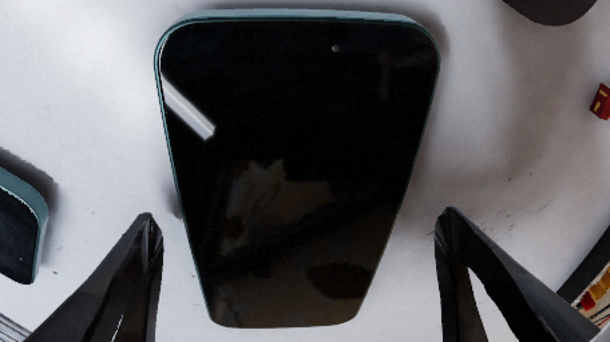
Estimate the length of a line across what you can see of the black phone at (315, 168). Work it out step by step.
Real size ≈ 7.0 cm
Edge pixels: (171, 168), (413, 168)
Size in the image = 413 - 171 = 242 px
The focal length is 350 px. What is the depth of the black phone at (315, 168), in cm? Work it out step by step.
Distance from the camera = focal length × real size / size in the image = 350 × 7.0 / 242 = 10.1 cm
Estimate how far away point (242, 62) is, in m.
0.078
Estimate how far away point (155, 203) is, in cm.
11.7
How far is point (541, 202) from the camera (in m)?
0.128
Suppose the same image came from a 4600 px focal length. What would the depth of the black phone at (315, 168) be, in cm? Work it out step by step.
Distance from the camera = focal length × real size / size in the image = 4600 × 7.0 / 242 = 133.1 cm
